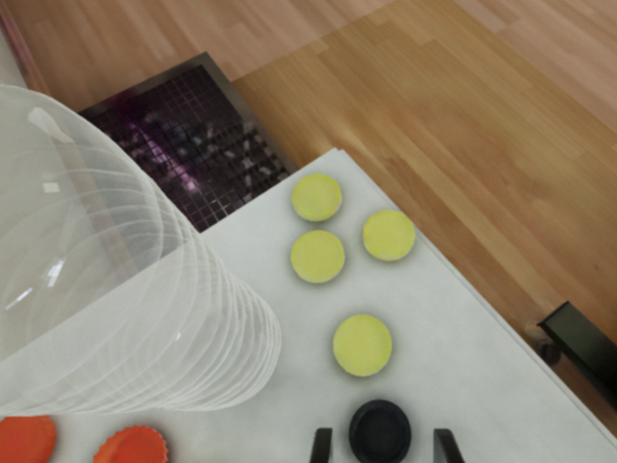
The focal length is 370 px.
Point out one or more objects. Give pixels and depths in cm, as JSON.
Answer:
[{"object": "tilted red chip", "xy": [125, 459], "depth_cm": 19.4}, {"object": "yellow chip", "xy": [364, 348], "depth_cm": 20.1}]

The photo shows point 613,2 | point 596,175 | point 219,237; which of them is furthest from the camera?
point 613,2

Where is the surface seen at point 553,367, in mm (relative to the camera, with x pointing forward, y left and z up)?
(718, -515, -287)

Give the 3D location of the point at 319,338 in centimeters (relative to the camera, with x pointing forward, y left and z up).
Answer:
(21.4, -0.7, -6.1)

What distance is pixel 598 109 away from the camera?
0.955 meters

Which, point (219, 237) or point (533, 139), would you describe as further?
point (533, 139)

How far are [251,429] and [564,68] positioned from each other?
1292 mm

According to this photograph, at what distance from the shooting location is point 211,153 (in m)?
1.063

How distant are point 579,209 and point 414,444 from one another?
92.1 centimetres

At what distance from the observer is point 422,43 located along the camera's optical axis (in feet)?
3.735

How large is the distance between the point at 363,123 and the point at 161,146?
0.559 meters

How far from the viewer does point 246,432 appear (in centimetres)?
20.0

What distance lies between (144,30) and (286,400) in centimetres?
141.6

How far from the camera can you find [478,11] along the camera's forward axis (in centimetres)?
116.6

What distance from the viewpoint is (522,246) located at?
832mm

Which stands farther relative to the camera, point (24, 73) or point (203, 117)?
point (24, 73)

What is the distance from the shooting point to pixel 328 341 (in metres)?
0.213

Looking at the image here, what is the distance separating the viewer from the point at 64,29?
1347 millimetres
